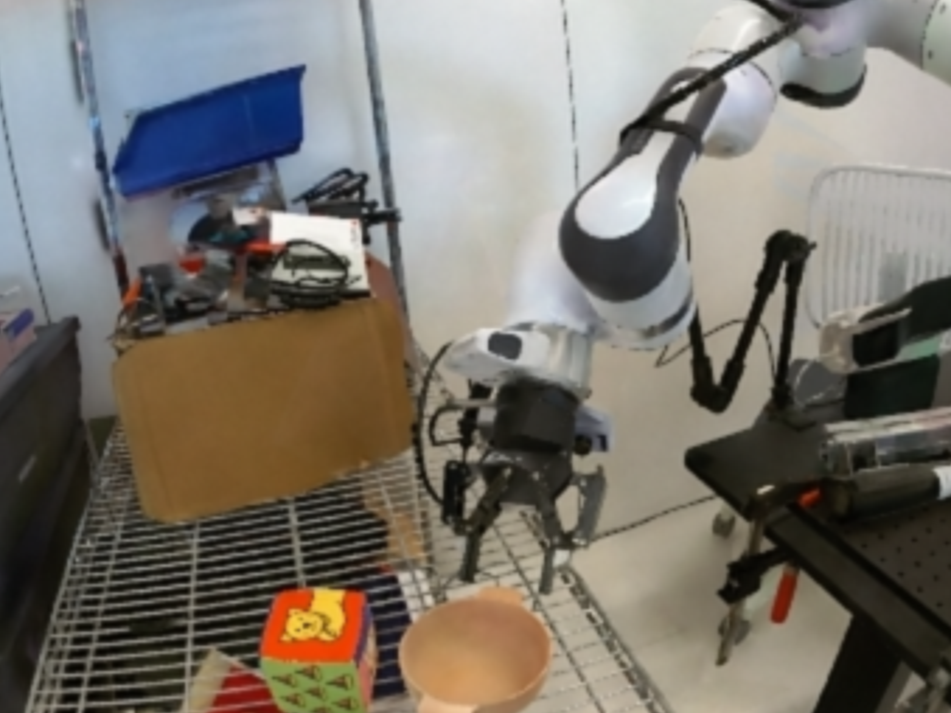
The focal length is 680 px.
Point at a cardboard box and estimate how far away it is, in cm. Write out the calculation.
Pixel: (324, 374)
Opposite edges: (123, 431), (403, 375)
Span in pixels = sqrt((403 - 123)**2 + (431 - 375)**2) = 286 px
True span ~ 35.5 cm
Depth = focal length * true span / span in pixels = 680 * 35.5 / 286 = 84.4 cm
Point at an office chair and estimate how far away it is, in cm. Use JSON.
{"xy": [896, 284], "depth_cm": 131.6}
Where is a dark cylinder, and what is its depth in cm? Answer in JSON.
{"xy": [941, 478], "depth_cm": 50.3}
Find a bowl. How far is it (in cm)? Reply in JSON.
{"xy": [478, 672], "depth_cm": 51.3}
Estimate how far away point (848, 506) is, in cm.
51.4
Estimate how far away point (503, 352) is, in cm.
55.8
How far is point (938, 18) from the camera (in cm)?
48.9
